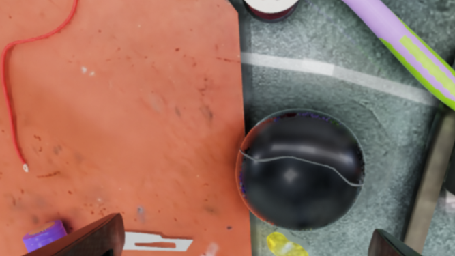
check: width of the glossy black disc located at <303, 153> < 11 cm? yes
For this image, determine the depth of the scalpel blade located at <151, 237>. 15.0 cm.
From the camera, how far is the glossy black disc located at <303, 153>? The camera is 11.5 cm from the glossy black disc located at <303, 153>.
